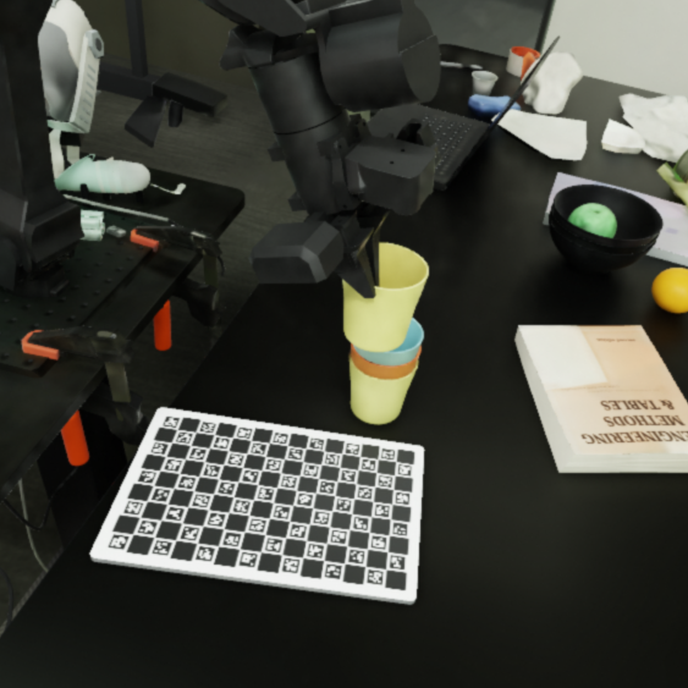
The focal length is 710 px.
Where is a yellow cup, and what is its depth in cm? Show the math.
Location: (411, 271)
Opposite edges: (359, 348), (397, 244)
Span in pixels = sqrt((397 - 359)**2 + (348 - 244)**2) = 111 px
Real span ~ 10.4 cm
Distance from the camera = focal length * real span / span in pixels = 710 * 10.4 / 111 = 66.5 cm
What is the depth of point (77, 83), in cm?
81.6
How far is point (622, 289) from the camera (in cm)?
114.5
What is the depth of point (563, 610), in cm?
68.4
